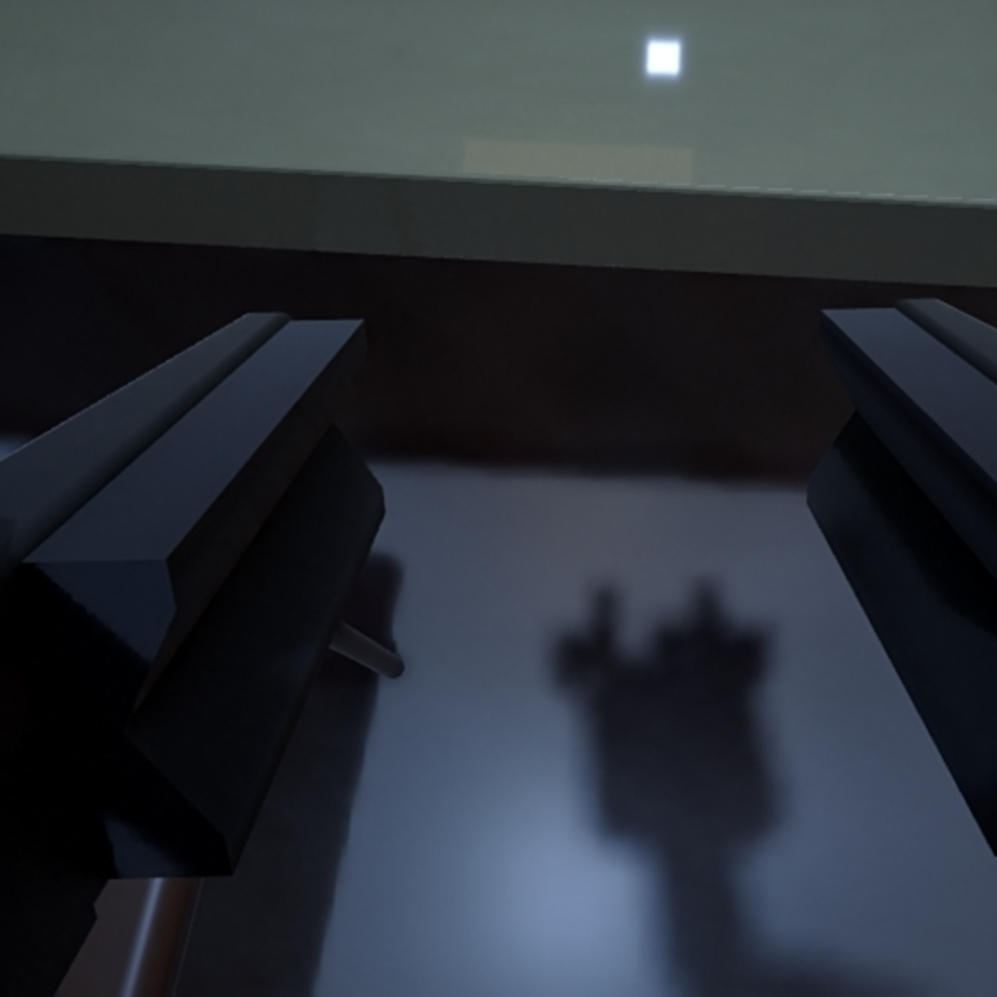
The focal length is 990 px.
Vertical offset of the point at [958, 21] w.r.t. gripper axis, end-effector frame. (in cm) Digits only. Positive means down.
-4.5
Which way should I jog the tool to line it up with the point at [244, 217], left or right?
left
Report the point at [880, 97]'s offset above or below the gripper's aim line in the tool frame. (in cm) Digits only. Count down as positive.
-2.6
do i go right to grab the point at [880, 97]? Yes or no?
yes
